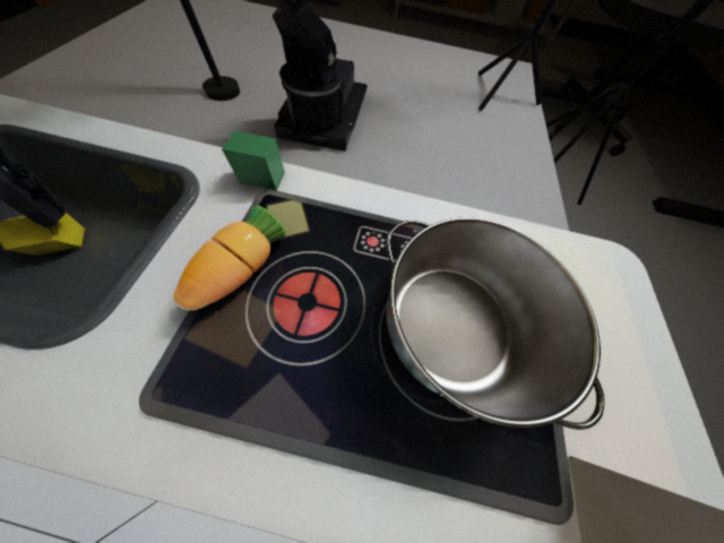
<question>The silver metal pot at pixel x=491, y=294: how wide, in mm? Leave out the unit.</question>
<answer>120</answer>
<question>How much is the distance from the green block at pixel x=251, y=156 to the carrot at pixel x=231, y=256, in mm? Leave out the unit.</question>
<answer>99</answer>
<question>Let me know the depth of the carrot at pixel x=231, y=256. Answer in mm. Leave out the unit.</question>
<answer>146</answer>
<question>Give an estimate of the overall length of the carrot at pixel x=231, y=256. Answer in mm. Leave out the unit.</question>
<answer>85</answer>
